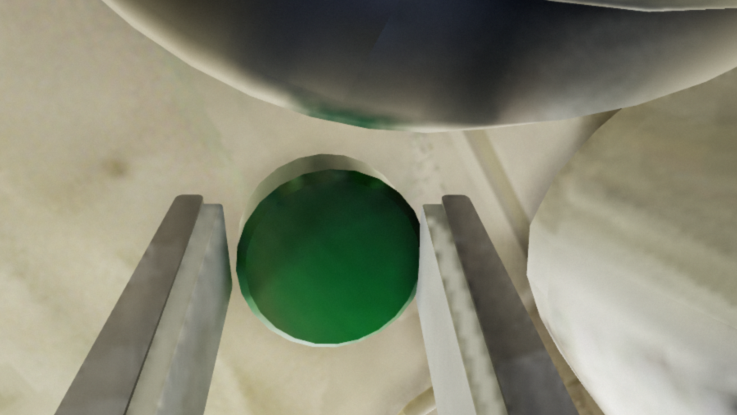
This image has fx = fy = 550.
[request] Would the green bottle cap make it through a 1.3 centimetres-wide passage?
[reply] no
